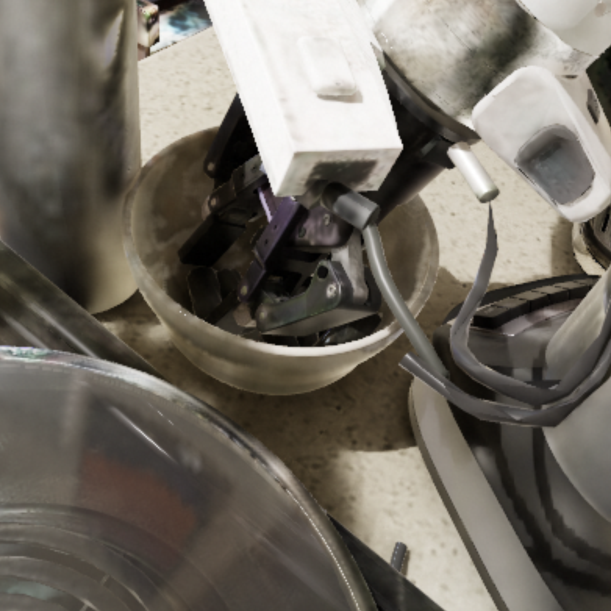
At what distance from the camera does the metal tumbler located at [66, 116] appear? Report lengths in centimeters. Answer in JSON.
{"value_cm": 34}
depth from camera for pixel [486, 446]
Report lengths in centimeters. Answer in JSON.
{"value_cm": 34}
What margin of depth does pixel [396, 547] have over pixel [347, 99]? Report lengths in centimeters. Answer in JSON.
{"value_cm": 13}
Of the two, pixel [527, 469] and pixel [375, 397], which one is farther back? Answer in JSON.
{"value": "pixel [375, 397]"}
